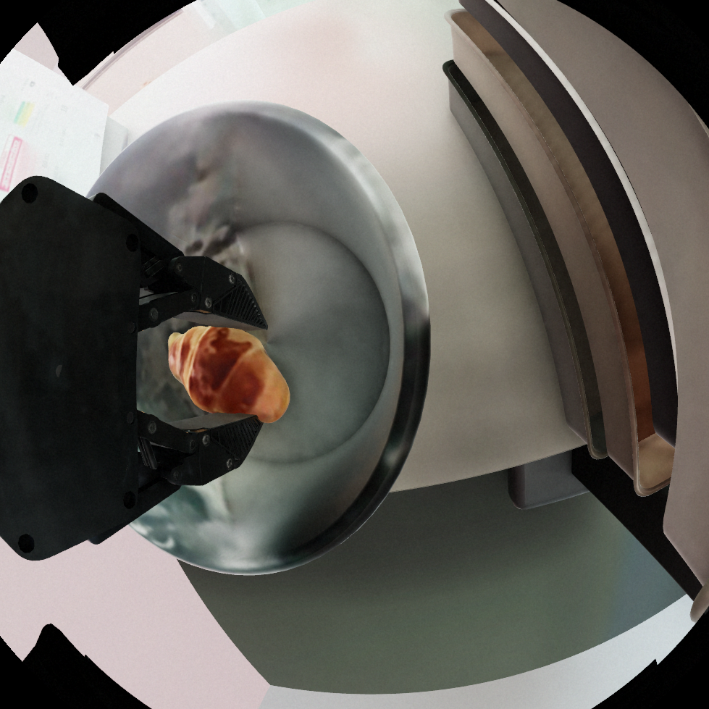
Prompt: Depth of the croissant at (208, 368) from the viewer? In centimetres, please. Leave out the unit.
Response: 16.6

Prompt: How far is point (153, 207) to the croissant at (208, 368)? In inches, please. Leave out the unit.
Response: 4.4

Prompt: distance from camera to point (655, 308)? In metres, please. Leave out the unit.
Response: 0.125

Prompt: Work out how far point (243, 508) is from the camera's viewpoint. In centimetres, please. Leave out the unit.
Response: 16.4

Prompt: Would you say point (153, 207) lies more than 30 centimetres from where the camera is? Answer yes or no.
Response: No

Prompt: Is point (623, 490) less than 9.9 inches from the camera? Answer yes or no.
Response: No

